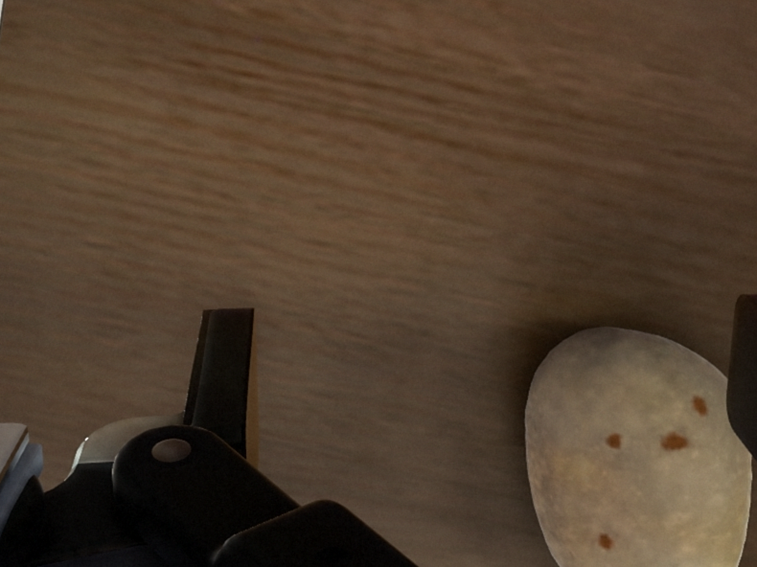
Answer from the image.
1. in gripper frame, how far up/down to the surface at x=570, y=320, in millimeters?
Shift 17 millimeters down.
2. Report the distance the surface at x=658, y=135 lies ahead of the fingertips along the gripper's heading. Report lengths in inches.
About 2 inches.
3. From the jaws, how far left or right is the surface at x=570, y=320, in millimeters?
25 millimeters right.
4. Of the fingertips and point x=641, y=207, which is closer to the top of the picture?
Point x=641, y=207 is closer to the top edge than the fingertips.
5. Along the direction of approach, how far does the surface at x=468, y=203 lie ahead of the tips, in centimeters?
Roughly 4 centimeters ahead of the tips.
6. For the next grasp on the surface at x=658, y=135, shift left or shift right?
Looks like right.
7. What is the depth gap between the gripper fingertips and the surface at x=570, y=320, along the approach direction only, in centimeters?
Estimated 4 centimeters.
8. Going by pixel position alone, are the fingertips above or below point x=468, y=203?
In the photo, the fingertips are below point x=468, y=203.
